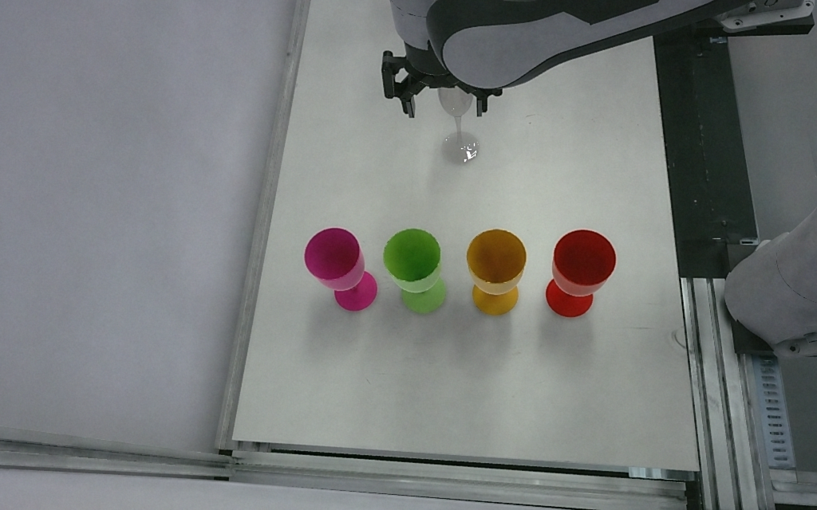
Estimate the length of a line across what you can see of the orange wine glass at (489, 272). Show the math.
Actual size ~ 7.3 cm
Opposite edges: (470, 272), (523, 272)
Size in the image = 523 - 470 = 53 px
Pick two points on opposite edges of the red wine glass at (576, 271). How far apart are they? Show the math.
Actual size ~ 7.7 cm
Opposite edges: (553, 257), (600, 287)
Size in the image = sqrt((600 - 553)**2 + (287 - 257)**2) = 56 px
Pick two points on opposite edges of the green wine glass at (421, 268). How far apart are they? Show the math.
Actual size ~ 7.5 cm
Opposite edges: (395, 282), (441, 259)
Size in the image = sqrt((441 - 395)**2 + (282 - 259)**2) = 51 px
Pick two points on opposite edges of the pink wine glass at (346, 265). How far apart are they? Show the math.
Actual size ~ 7.6 cm
Opposite edges: (324, 285), (362, 252)
Size in the image = sqrt((362 - 324)**2 + (285 - 252)**2) = 50 px
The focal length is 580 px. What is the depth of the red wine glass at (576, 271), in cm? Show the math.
Depth = focal length * actual size / size in the image = 580 * 7.7 / 56 = 79.8 cm
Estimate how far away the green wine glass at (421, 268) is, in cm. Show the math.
Depth = focal length * actual size / size in the image = 580 * 7.5 / 51 = 85.3 cm
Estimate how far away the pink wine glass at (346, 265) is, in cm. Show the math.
Depth = focal length * actual size / size in the image = 580 * 7.6 / 50 = 88.2 cm
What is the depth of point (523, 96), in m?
1.11
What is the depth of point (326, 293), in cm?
100.4
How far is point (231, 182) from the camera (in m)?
1.02
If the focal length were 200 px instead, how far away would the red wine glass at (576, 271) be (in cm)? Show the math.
Depth = focal length * actual size / size in the image = 200 * 7.7 / 56 = 27.5 cm
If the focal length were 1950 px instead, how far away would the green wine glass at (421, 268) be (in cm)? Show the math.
Depth = focal length * actual size / size in the image = 1950 * 7.5 / 51 = 286.8 cm
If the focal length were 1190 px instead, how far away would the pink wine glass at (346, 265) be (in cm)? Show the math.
Depth = focal length * actual size / size in the image = 1190 * 7.6 / 50 = 180.9 cm
